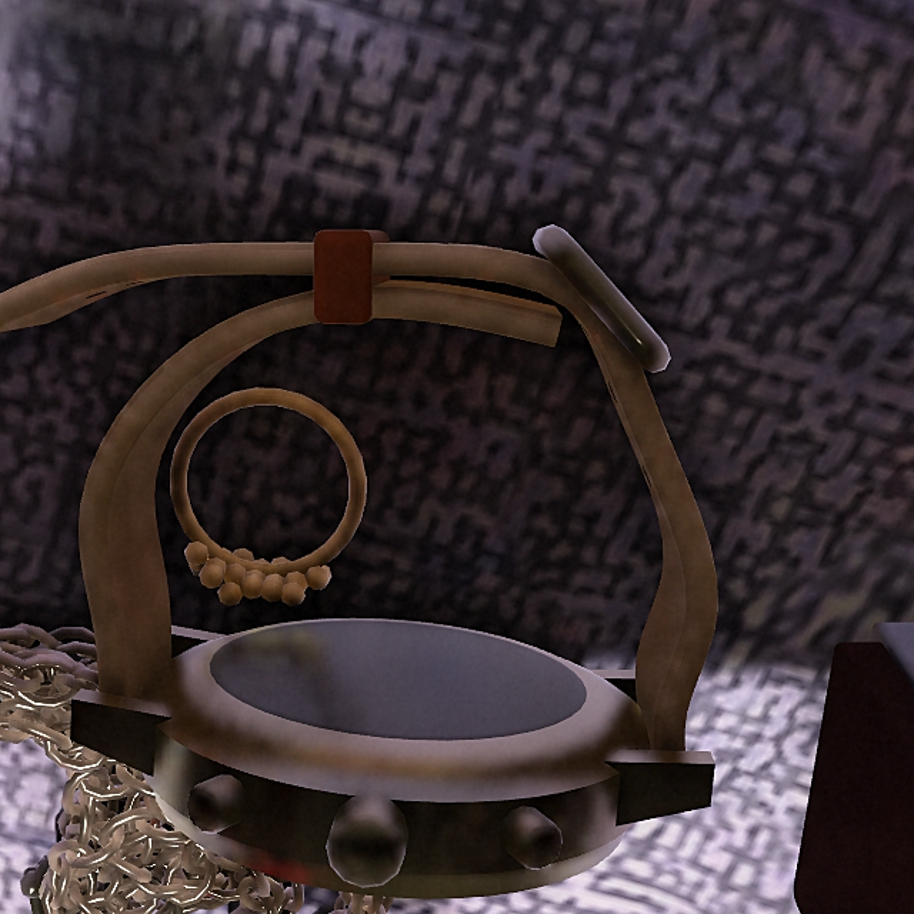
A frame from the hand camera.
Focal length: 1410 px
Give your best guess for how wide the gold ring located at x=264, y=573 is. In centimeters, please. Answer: 1.9 centimeters
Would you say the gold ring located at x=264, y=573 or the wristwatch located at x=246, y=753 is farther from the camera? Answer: The gold ring
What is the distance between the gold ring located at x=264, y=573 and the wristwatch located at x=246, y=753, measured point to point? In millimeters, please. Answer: 33 millimeters
